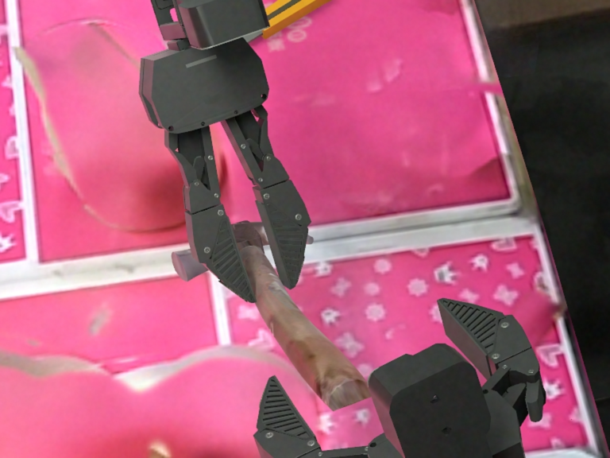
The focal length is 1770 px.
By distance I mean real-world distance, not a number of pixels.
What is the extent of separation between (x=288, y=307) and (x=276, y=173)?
0.313 feet

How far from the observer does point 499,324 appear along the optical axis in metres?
1.029

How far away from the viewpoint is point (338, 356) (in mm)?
1144

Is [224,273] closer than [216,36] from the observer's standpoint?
No

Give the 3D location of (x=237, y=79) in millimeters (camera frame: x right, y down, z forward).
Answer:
(-47, -103, 1211)

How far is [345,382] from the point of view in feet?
3.644

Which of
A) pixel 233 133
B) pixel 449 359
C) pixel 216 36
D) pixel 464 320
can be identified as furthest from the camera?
pixel 233 133

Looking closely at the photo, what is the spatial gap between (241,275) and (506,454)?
367 millimetres

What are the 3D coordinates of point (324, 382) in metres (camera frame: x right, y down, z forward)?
(0.012, 0.097, 1.122)

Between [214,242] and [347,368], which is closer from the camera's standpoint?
[347,368]

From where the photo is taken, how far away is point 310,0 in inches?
64.11

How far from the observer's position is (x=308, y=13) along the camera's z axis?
64.41 inches

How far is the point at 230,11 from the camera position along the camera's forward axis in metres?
1.108

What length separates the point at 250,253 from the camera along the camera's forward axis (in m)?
1.297

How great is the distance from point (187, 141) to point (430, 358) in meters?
0.415

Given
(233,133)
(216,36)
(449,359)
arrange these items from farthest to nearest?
(233,133) → (216,36) → (449,359)

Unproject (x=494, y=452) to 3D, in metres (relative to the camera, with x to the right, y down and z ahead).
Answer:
(0.099, 0.116, 0.919)

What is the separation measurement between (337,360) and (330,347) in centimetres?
2.2

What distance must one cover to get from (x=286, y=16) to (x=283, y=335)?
50.2 centimetres

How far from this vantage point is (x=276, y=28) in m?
1.619

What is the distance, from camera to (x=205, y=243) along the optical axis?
4.054 feet

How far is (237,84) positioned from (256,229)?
0.506ft

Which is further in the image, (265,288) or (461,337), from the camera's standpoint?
(265,288)
